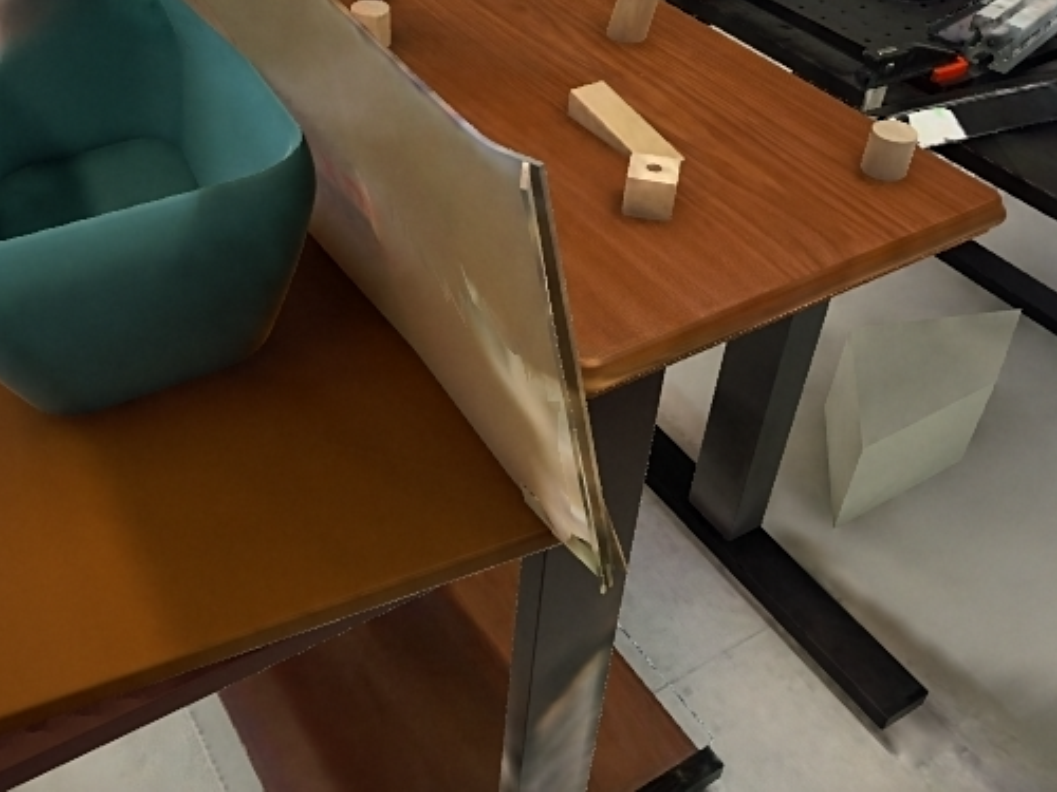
Would you say the wooden cube at pixel (658,197) is wider than 1.3 centimeters? -> Yes
The upright flat panel and the teal tub: which one is nearer to the camera? -> The upright flat panel
Find the depth of the wooden cube at pixel (658,197). [cm] -> 67.1 centimeters
If I drew a straight line from the upright flat panel at pixel (442,191) to the wooden cube at pixel (658,197), how long would it be? [cm] -> 19.5 centimeters
